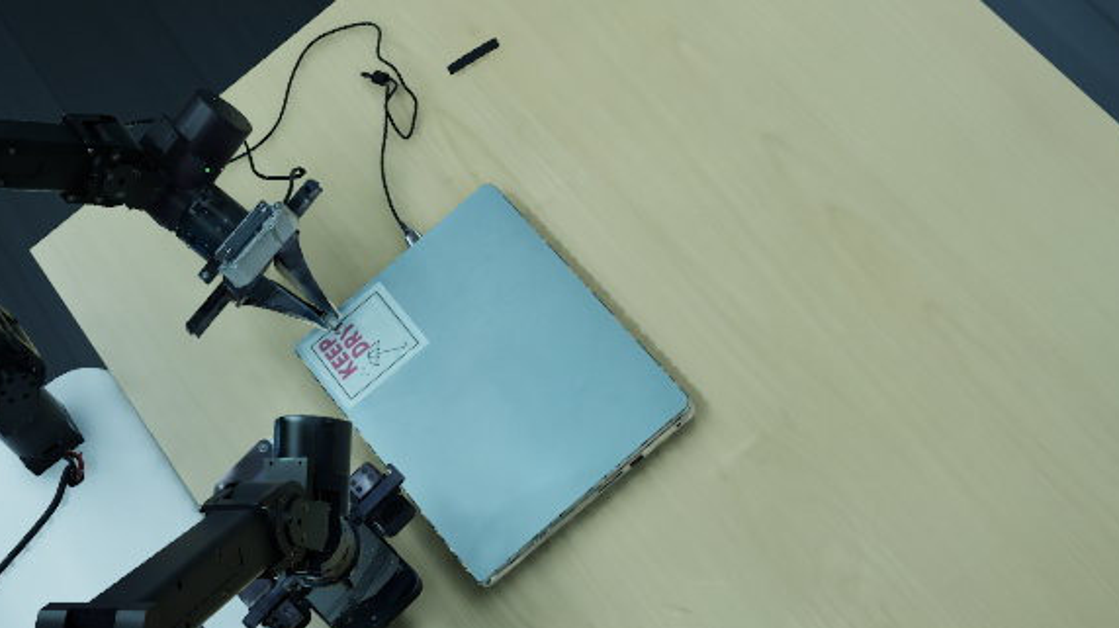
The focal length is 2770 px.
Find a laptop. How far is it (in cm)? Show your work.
Location: (501, 366)
Endpoints: (380, 459), (587, 285)
Apparent size = √((587 − 380)² + (459 − 285)²) = 270 px
True size ≈ 22.7 cm
Distance from the camera = focal length × true size ÷ apparent size = 2770 × 22.7 ÷ 270 = 232.9 cm
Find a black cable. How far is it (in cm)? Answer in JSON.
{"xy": [376, 79], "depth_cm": 256.2}
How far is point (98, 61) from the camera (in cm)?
382.8
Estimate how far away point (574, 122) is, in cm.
245.5
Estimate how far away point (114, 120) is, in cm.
235.0
